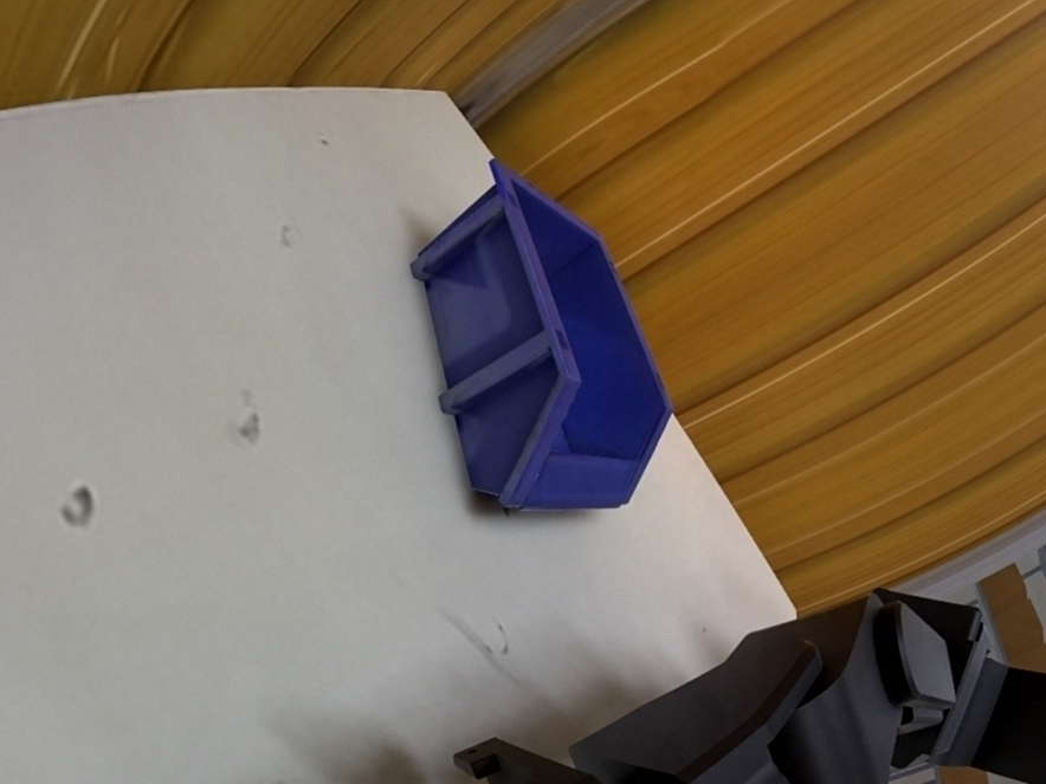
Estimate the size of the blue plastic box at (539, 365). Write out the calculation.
Physical span ≈ 18.3 cm
Edges: (474, 202), (597, 509)
Apparent span = √((597 - 474)² + (509 - 202)²) = 331 px
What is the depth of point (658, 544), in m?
0.405
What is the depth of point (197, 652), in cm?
13.6
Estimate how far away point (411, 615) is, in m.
0.208
